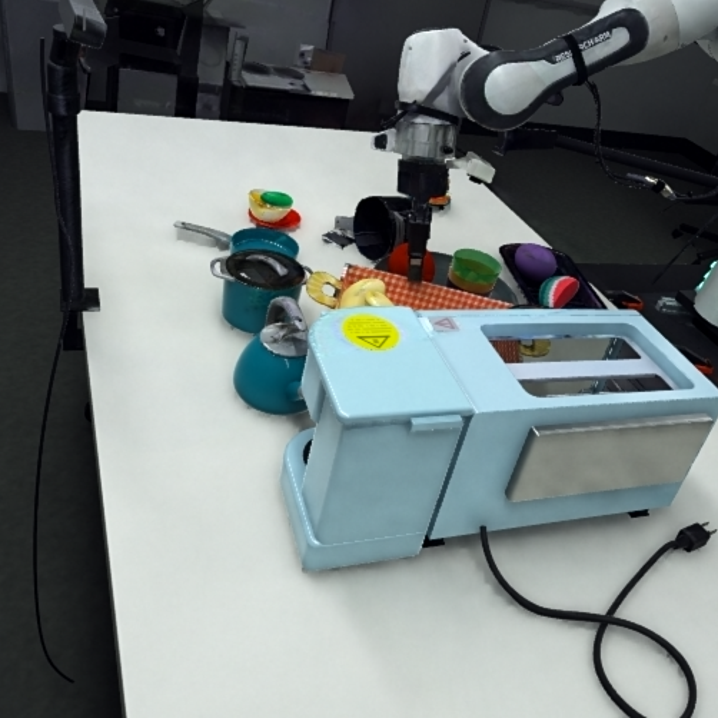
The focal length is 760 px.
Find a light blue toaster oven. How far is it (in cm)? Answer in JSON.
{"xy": [435, 419], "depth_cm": 68.6}
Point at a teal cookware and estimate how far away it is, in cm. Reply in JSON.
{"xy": [265, 379], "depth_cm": 92.2}
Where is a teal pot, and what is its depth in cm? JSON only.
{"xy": [246, 306], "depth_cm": 104.5}
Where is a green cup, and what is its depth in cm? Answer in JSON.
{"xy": [481, 265], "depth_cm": 121.0}
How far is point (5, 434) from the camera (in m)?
1.813
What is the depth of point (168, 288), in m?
1.126
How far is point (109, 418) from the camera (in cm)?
87.0
